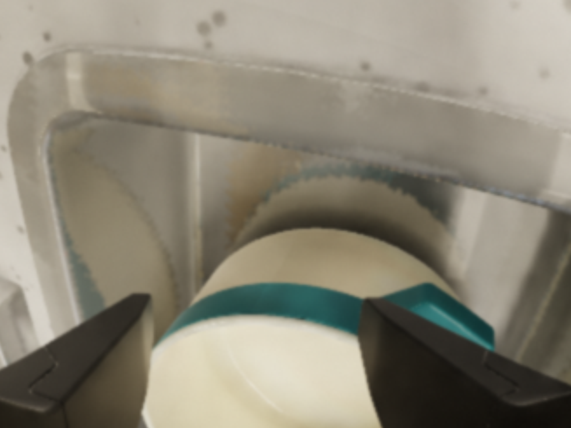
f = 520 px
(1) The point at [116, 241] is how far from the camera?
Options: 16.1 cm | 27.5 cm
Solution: 16.1 cm
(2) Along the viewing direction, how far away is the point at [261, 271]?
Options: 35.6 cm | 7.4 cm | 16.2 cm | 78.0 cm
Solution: 16.2 cm
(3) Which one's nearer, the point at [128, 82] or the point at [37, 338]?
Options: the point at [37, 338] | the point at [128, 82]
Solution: the point at [128, 82]
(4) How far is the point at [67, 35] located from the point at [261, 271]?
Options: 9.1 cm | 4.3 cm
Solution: 9.1 cm
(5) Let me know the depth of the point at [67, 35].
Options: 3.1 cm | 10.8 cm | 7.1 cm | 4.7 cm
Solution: 10.8 cm
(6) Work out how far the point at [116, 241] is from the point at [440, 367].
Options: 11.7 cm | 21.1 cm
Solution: 11.7 cm
